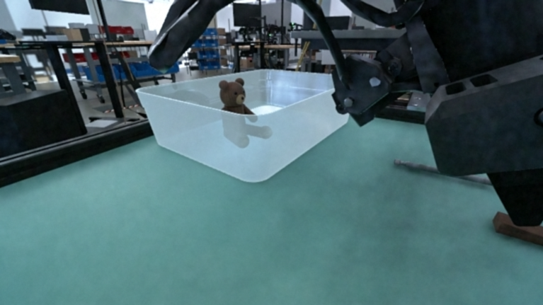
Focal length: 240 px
- How far off is the spot at (81, 266) from whoever took this picture (millimeters)?
= 139
- Let me know whether the spot at (406, 37) is farther from the camera than 56 millimetres. Return a boolean.
= true
- The spot at (537, 276) or the spot at (528, 104): which one is nearer the camera?
= spot at (528, 104)
